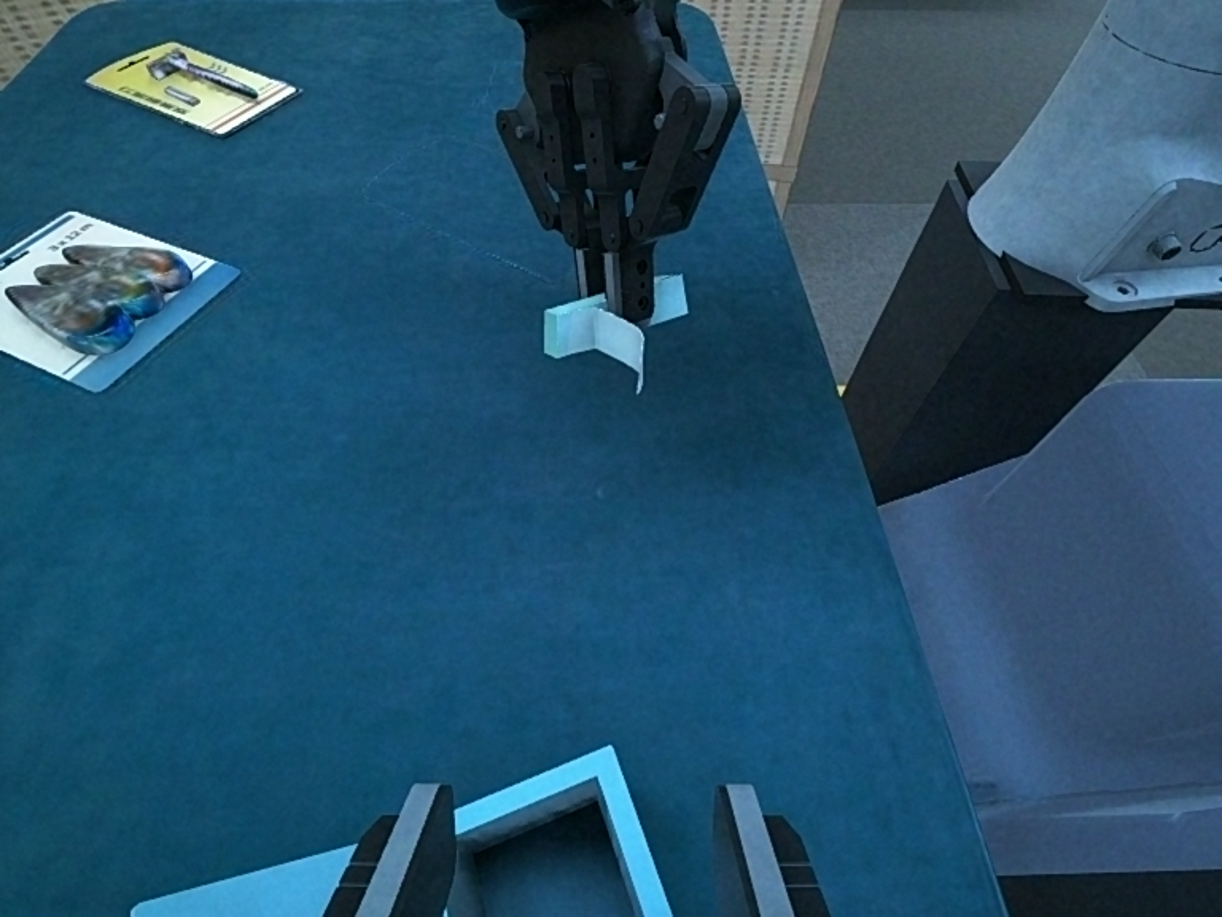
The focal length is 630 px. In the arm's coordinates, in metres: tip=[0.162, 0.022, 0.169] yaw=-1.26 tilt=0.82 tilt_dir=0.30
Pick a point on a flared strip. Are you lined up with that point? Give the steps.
Flared strip: pixel (557, 335)
Spot straight below the gripper: (592, 862)
Offset right in the picture: about -0.019 m
Offset up in the picture: about 0.191 m
Picture right, in the arm's axes = (cos(yaw), sin(yaw)) = (cos(-1.26), sin(-1.26)) = (0.306, -0.952)
Picture up, in the arm's axes = (-sin(yaw), cos(yaw)) = (0.952, 0.306)
Move = offset right * picture right + offset up * picture up = -0.019 * (0.306, -0.952) + 0.191 * (0.952, 0.306) = (0.176, 0.077) m
Goal = tip + move = (0.162, 0.022) + (0.176, 0.077) = (0.338, 0.099) m
Length of the move = sqrt(0.176^2 + 0.077^2) = 0.192 m
Lined up (within 0.02 m)? 0.192 >= 0.02, so no
